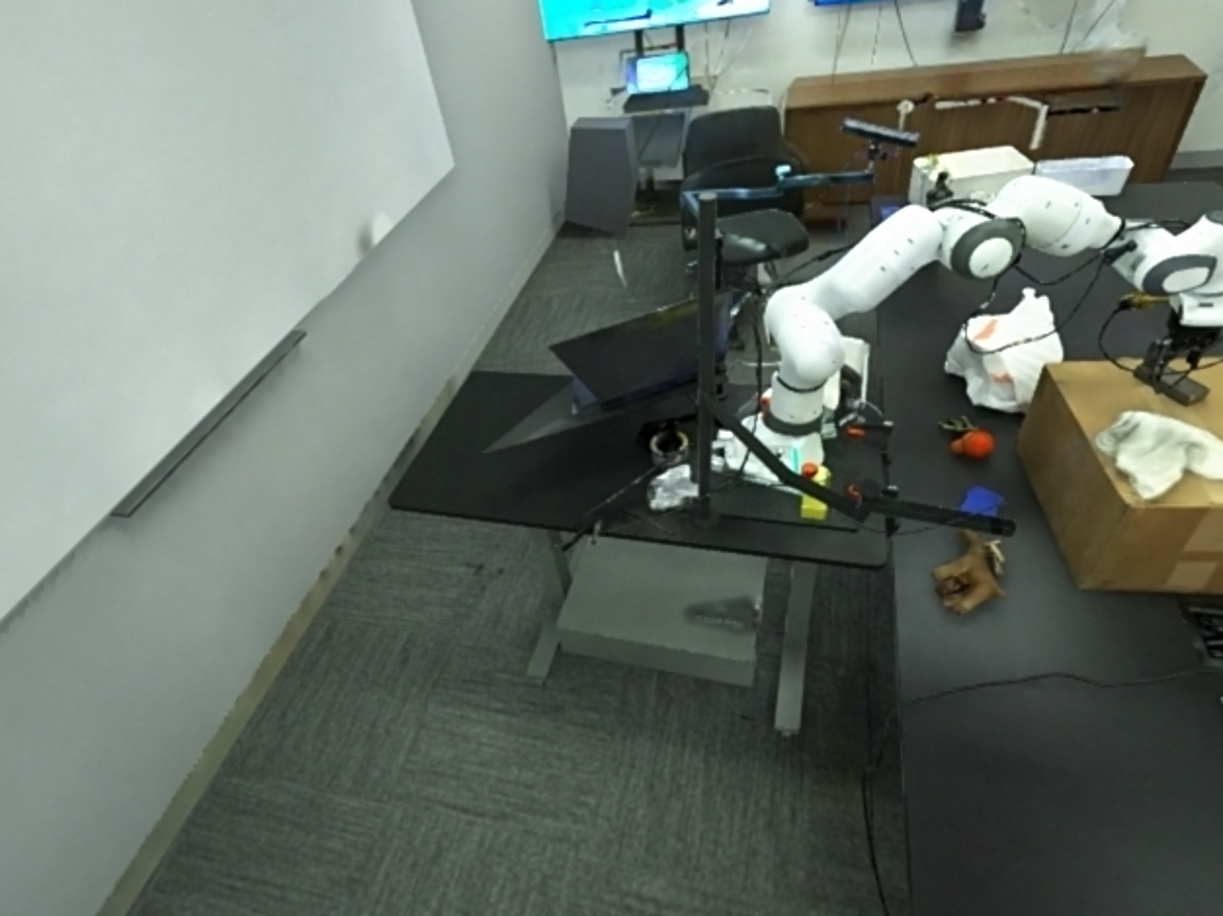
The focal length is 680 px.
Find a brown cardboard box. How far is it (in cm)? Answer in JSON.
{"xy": [1218, 540], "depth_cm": 129.5}
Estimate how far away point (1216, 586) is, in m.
1.38
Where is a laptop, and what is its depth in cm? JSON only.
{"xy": [610, 364], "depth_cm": 154.3}
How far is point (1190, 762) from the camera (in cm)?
118.2
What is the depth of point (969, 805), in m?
1.19
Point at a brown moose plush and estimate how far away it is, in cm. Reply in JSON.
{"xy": [968, 569], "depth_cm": 147.9}
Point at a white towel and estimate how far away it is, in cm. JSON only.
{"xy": [1161, 467], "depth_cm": 129.4}
